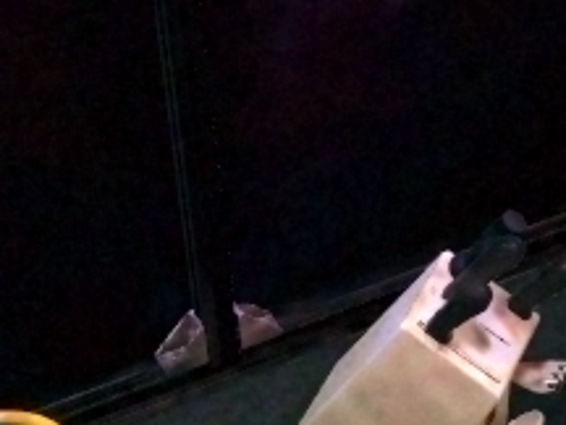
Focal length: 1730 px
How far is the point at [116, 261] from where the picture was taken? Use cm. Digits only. 100.9
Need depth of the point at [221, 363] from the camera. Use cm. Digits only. 106.3
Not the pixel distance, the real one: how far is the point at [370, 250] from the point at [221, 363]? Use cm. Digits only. 12.0
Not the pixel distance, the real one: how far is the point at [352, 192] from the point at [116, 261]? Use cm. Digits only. 15.4
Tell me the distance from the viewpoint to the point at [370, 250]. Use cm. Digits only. 109.6
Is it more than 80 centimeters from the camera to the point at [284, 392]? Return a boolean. true
